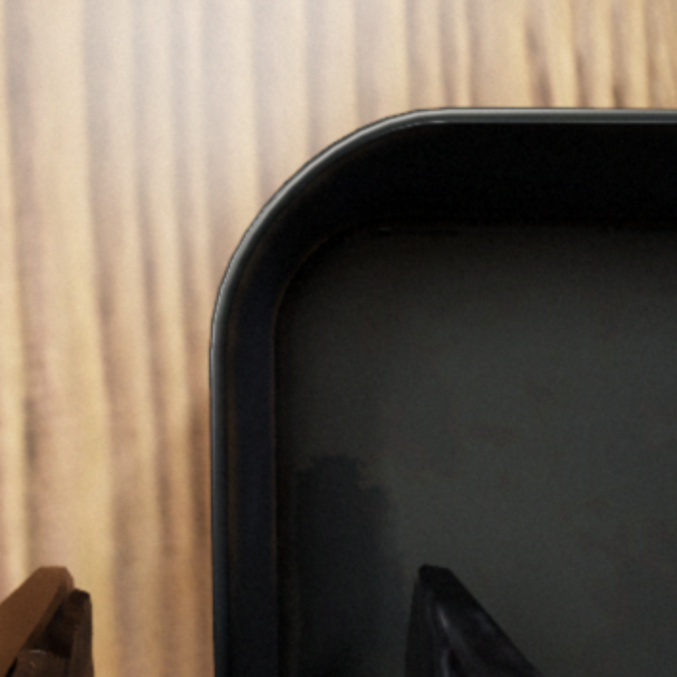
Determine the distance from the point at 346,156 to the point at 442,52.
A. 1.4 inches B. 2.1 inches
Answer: B
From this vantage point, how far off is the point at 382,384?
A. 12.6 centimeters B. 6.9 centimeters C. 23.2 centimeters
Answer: A
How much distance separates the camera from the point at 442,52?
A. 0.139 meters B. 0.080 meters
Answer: A
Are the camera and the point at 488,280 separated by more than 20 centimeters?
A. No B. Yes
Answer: A
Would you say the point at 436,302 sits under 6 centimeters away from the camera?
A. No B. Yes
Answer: A
